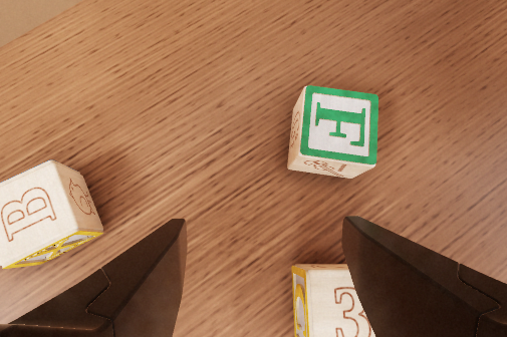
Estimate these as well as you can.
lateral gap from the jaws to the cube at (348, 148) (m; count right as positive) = 0.035
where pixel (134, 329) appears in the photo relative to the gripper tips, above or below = below
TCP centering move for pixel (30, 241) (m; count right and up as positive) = (-0.081, -0.014)
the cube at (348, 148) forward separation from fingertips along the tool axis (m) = 0.036
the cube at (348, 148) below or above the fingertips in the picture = above
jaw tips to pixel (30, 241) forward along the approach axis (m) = 0.018
